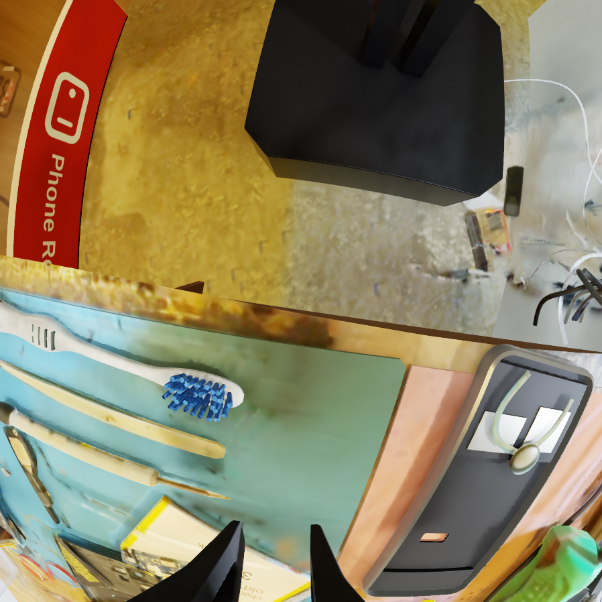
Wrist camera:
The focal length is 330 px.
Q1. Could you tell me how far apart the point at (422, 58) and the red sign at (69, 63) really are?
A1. I get 98.6 cm.

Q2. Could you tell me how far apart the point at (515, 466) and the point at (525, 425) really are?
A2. I get 1.9 cm.

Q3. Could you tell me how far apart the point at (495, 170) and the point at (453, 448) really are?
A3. I get 75.4 cm.

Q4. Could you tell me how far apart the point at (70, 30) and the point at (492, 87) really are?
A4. I get 120.2 cm.

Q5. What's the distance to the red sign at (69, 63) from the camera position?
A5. 64.2 cm, roughly.

